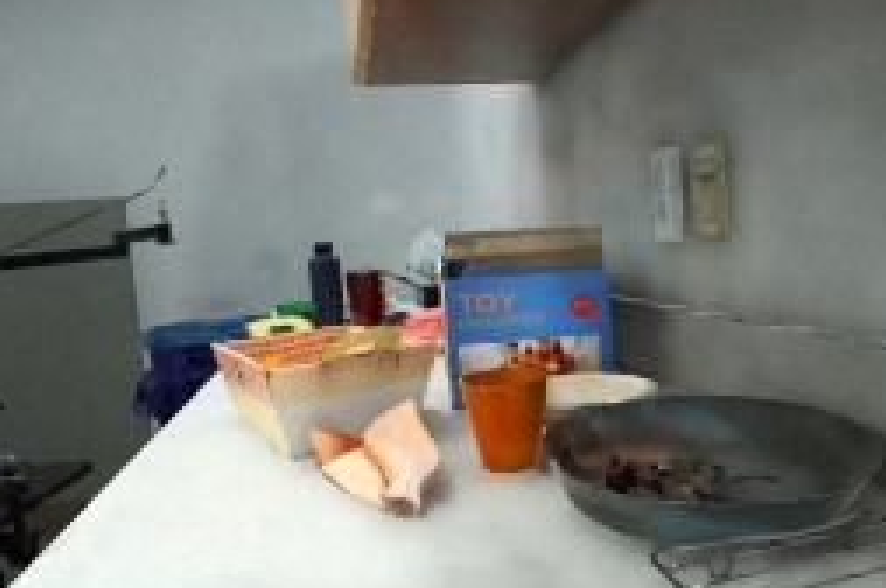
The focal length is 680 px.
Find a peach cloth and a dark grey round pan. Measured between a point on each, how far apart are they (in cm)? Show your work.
Peach cloth: at (379, 463), depth ≈ 58.3 cm
Dark grey round pan: at (775, 453), depth ≈ 56.9 cm
Difference in the image plane ≈ 33.6 cm
Depth difference = 58.3 − 56.9 = 1.4 cm
Distance = √(difference in the image plane² + depth difference²) = √(33.6² + 1.4²) = 33.6 cm
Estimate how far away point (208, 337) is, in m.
2.162
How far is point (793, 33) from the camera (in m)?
0.587
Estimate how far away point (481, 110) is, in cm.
177.2
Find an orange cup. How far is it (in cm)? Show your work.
Pixel: (516, 432)
Edge pixels: (469, 420), (542, 420)
Size in the image = 542 − 469 = 73 px
Real size ≈ 6.3 cm
Distance = focal length × real size ÷ size in the image = 680 × 6.3 ÷ 73 = 58.7 cm
